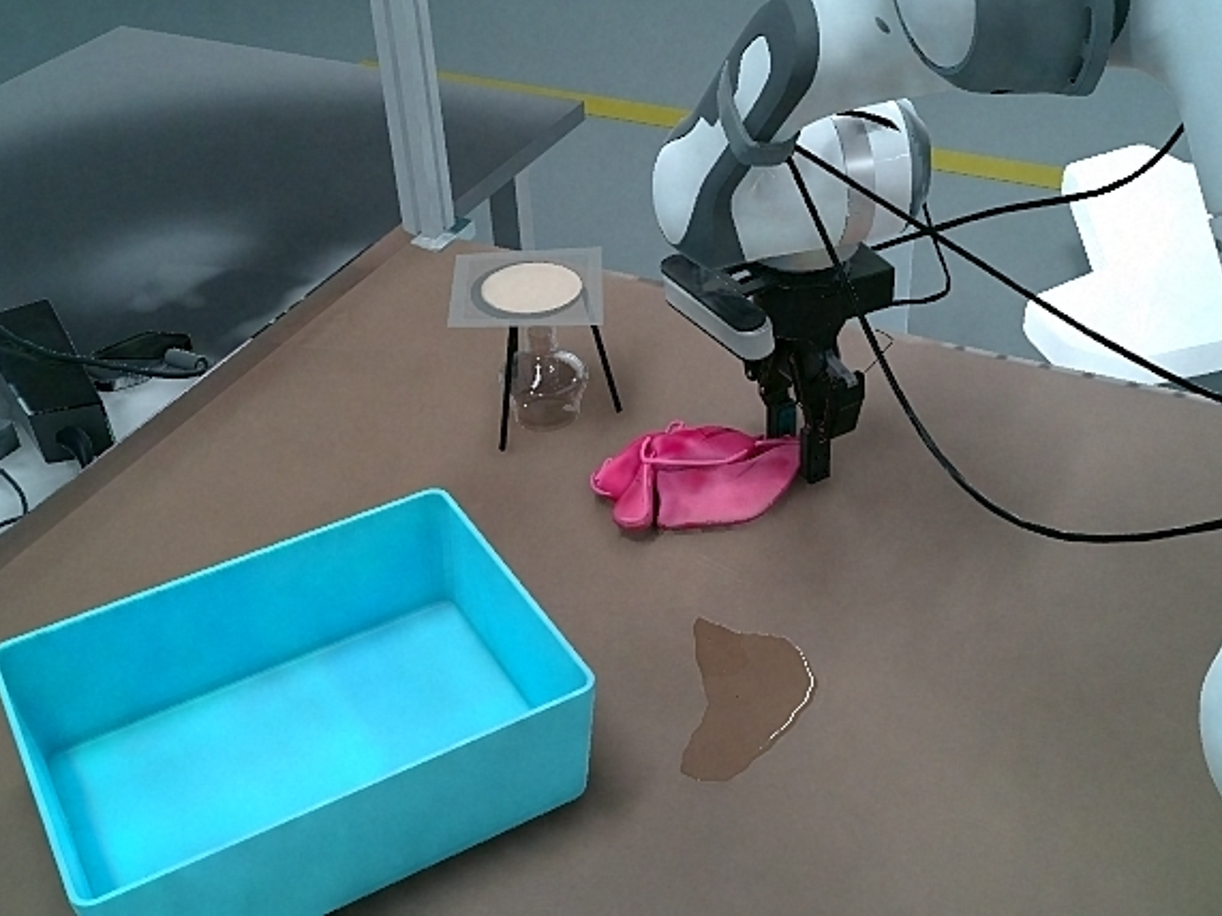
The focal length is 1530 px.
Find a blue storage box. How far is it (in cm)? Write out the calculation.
Pixel: (212, 775)
Edges: (43, 821), (560, 635)
Size in pixels = √((560 − 43)² + (821 − 635)²) = 549 px
Real size ≈ 33.7 cm
Distance from the camera = focal length × real size / size in pixels = 1530 × 33.7 / 549 = 93.9 cm
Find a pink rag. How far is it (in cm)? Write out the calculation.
Pixel: (690, 456)
Edges: (590, 476), (793, 476)
Size in pixels = 793 − 590 = 203 px
Real size ≈ 16.4 cm
Distance from the camera = focal length × real size / size in pixels = 1530 × 16.4 / 203 = 123.6 cm
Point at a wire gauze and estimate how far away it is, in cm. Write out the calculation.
Pixel: (510, 292)
Edges: (451, 288), (601, 285)
Size in pixels = √((601 − 451)² + (288 − 285)²) = 150 px
Real size ≈ 12.5 cm
Distance from the camera = focal length × real size / size in pixels = 1530 × 12.5 / 150 = 127.5 cm
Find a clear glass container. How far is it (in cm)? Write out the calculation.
Pixel: (538, 386)
Edges: (548, 353), (548, 431)
Size in pixels = 431 − 353 = 78 px
Real size ≈ 6.8 cm
Distance from the camera = focal length × real size / size in pixels = 1530 × 6.8 / 78 = 133.4 cm
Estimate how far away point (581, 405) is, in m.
1.35
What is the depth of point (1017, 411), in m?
1.32
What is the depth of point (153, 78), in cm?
208.8
